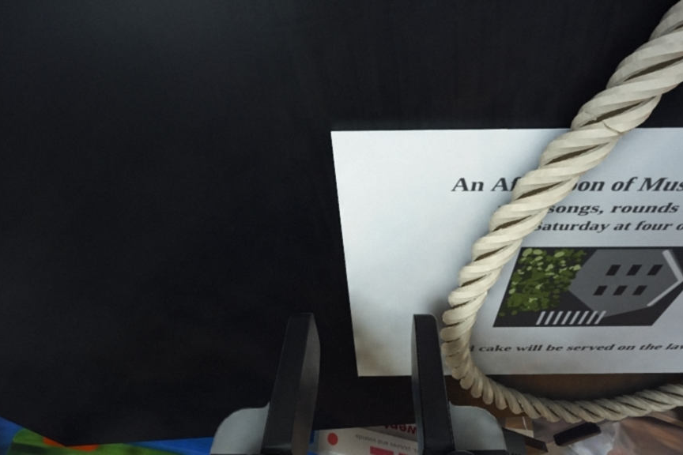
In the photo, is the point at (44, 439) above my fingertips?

No.

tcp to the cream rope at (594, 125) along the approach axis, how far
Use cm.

Something like 0.7 cm.

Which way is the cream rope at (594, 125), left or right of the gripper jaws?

The cream rope at (594, 125)? right.

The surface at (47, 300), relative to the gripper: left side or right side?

Left, judging by the image.

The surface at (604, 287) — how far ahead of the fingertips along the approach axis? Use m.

About 0.017 m, forward only.

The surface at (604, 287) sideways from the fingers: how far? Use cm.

8.5 cm right, approximately.

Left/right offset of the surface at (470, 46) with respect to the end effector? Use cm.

From here, 2.4 cm right.

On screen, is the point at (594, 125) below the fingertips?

No.

